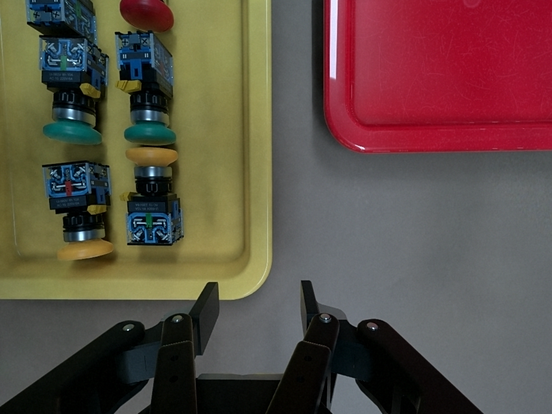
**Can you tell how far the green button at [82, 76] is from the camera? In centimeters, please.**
20 centimeters

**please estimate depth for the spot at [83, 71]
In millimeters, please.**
205 millimeters

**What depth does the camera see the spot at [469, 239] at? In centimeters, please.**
24 centimeters

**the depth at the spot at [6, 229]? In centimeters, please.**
24 centimeters

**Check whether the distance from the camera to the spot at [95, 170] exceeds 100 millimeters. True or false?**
True

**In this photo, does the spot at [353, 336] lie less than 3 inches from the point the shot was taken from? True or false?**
False

